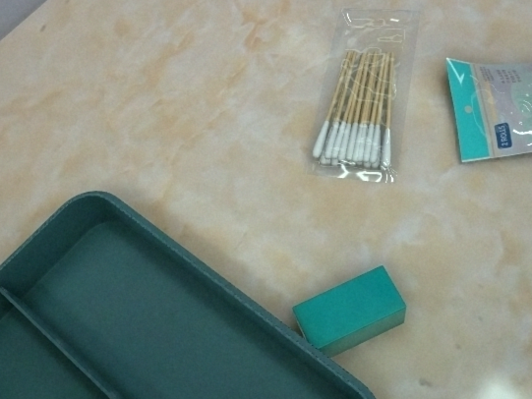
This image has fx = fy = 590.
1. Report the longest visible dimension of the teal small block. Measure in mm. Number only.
52
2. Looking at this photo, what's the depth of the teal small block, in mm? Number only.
290
